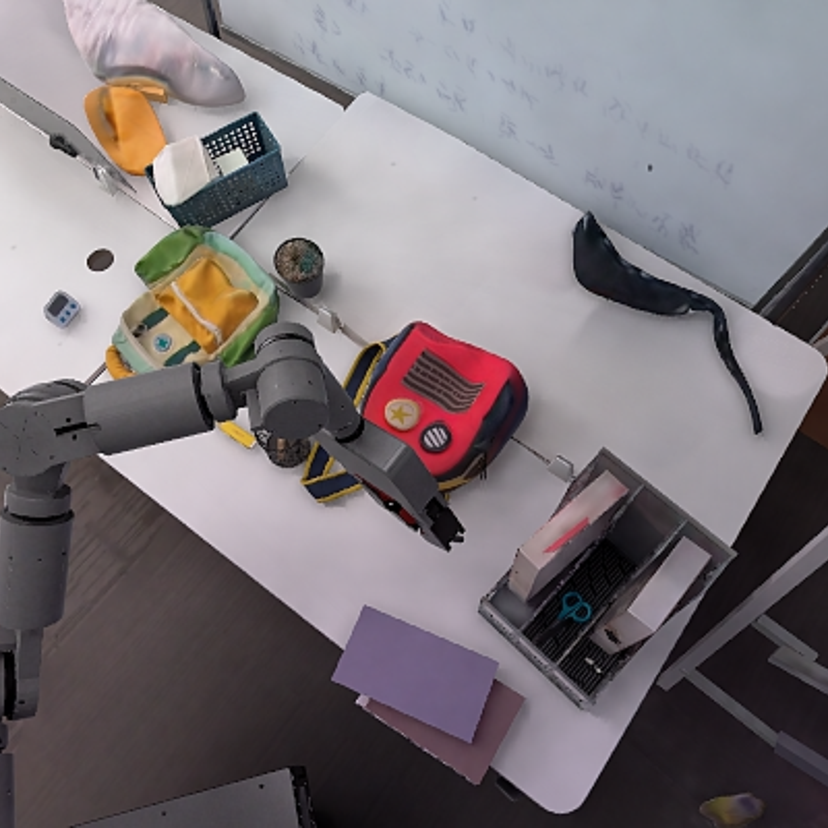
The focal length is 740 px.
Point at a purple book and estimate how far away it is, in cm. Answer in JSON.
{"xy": [404, 671], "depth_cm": 121.3}
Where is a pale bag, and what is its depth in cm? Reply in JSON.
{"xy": [174, 63], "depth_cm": 178.0}
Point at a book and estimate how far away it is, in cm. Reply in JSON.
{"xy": [586, 514], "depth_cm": 108.8}
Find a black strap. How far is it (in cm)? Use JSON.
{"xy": [603, 268], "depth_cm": 154.9}
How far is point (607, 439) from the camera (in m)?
1.423
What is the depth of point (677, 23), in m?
1.182
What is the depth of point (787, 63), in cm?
112.1
